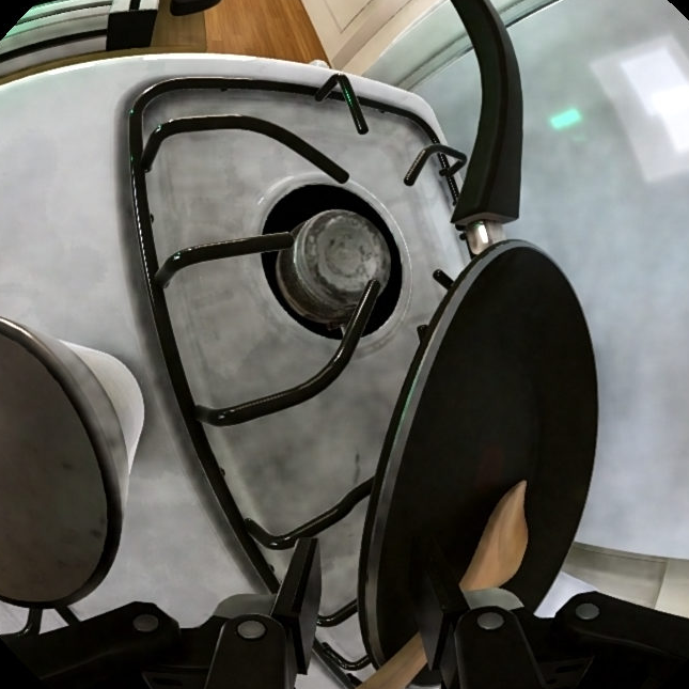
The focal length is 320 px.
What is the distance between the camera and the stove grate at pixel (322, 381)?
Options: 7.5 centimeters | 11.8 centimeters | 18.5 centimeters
11.8 centimeters
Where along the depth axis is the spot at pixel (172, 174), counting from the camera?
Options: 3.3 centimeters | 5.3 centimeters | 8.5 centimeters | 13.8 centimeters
13.8 centimeters
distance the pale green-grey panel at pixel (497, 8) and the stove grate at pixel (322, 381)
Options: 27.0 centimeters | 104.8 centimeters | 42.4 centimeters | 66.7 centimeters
42.4 centimeters
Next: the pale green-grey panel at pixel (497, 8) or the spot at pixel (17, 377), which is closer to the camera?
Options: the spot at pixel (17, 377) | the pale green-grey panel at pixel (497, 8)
the spot at pixel (17, 377)
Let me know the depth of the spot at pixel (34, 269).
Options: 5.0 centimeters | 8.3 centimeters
8.3 centimeters
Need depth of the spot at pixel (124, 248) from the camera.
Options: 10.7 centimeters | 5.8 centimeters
10.7 centimeters
